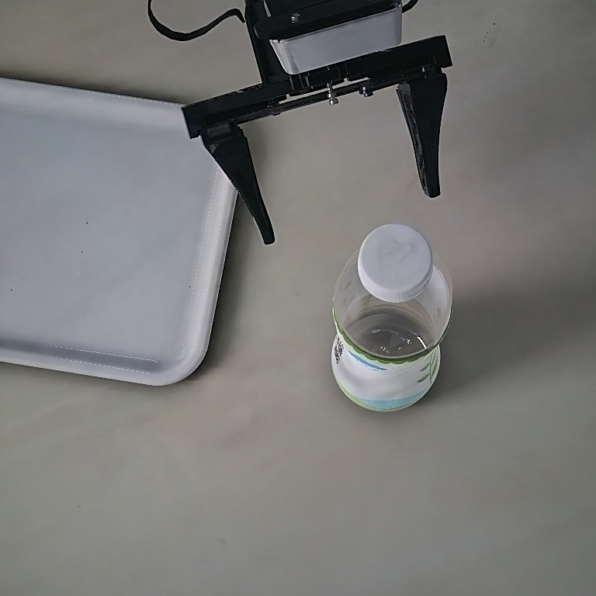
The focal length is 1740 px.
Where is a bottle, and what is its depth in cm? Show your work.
Pixel: (373, 362)
Edge pixels: (336, 327), (446, 333)
Span in pixels = √((446 - 336)² + (333 - 327)²) = 110 px
Physical span ≈ 6.4 cm
Distance = focal length × physical span / span in pixels = 1740 × 6.4 / 110 = 101.2 cm
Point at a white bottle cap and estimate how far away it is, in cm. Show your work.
Pixel: (387, 251)
Edge pixels: (395, 223), (395, 300)
Span in pixels = 300 - 223 = 77 px
Physical span ≈ 4.1 cm
Distance = focal length × physical span / span in pixels = 1740 × 4.1 / 77 = 92.6 cm
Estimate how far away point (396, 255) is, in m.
0.93
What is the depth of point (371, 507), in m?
1.12
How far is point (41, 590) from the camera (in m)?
1.11
